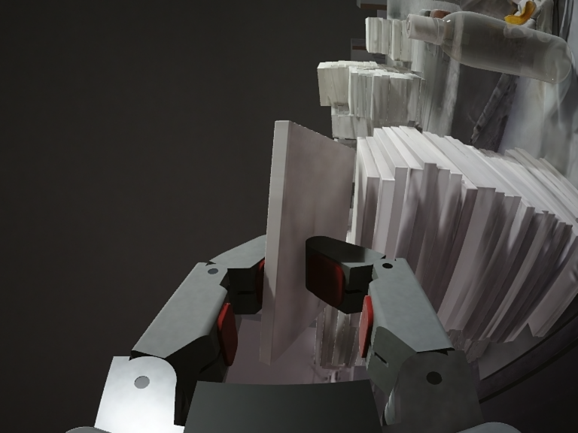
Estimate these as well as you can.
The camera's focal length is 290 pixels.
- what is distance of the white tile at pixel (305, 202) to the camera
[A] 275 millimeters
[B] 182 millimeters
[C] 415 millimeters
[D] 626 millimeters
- B
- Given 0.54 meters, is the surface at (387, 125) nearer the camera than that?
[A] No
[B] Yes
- A
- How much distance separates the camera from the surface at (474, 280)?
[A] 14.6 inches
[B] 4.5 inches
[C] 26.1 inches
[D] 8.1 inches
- D
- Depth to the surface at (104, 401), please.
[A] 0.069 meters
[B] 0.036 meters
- A
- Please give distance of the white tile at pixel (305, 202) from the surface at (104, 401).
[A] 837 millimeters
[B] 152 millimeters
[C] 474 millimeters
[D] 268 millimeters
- B
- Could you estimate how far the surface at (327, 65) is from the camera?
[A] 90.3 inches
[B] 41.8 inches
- B
